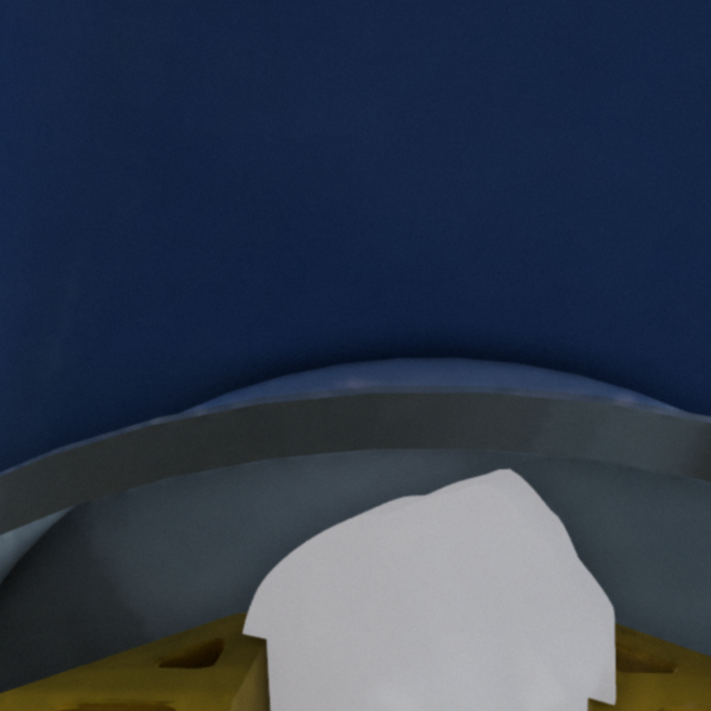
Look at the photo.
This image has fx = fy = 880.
**Along the viewing direction, how far away is the point at column 414, row 468 in meters?**
around 0.116 m

**Quick check: how far is the point at column 442, row 104 from the point at column 414, row 468 in meters?**
around 0.047 m

**How much distance separates the camera from the point at column 526, row 660 in meters?**
around 0.072 m

**How far is the point at column 667, row 604 from where the picture was taken in meters?**
around 0.117 m

**Could you check if the point at column 585, row 7 is closer to the camera than 0.24 m?**
yes

